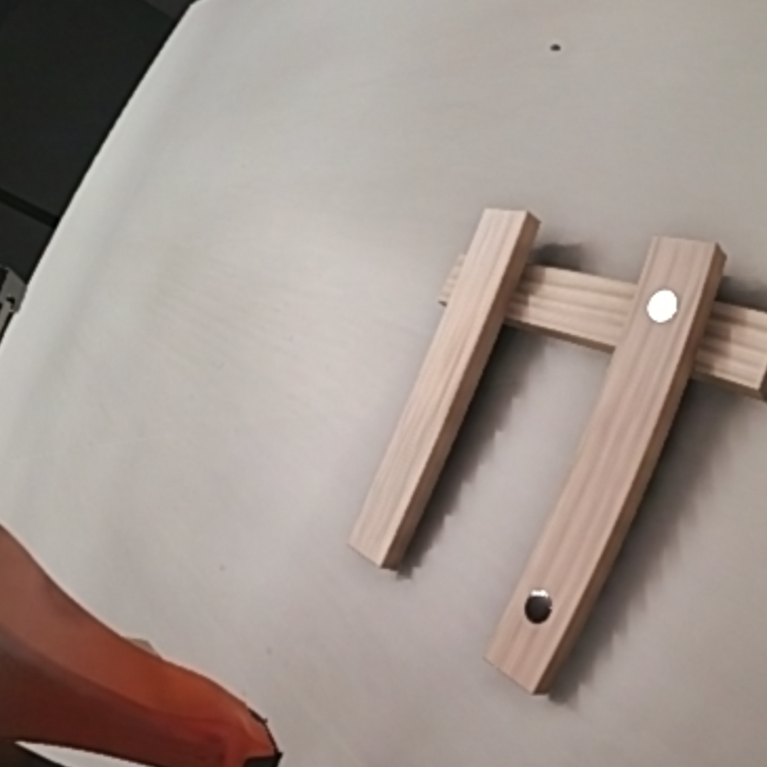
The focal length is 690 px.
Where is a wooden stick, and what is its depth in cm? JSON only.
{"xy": [576, 565], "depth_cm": 14.2}
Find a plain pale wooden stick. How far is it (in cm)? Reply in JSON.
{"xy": [513, 239], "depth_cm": 18.1}
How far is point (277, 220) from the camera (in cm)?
33.3
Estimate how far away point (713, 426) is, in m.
0.136
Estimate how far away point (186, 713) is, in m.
0.114
